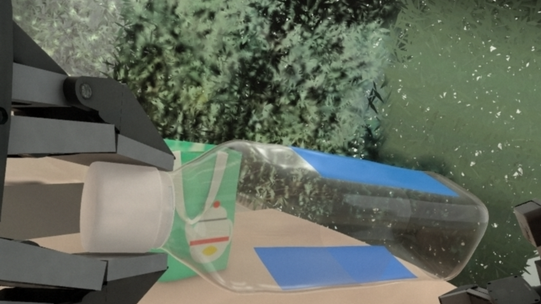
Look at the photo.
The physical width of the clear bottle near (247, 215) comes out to 6.7 cm.
